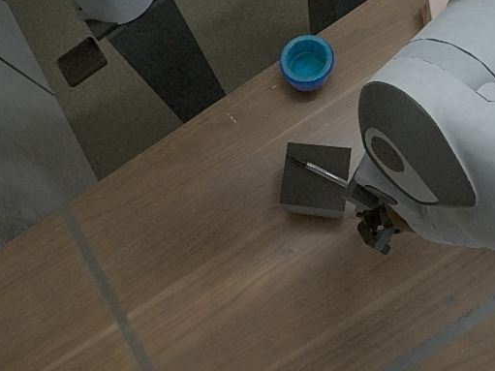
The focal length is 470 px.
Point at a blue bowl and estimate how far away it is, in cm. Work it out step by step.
Position in the image: (308, 75)
Endpoints: (288, 80), (326, 42)
Apparent size = sqrt((326 - 288)^2 + (80 - 42)^2) = 54 px
Actual size: about 7.9 cm
Distance from the camera = focal length * actual size / apparent size = 470 * 7.9 / 54 = 68.8 cm
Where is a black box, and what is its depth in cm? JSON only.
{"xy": [303, 192], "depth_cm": 63.3}
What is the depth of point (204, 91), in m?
1.198
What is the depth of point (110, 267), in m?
0.747
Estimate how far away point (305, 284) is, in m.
0.680
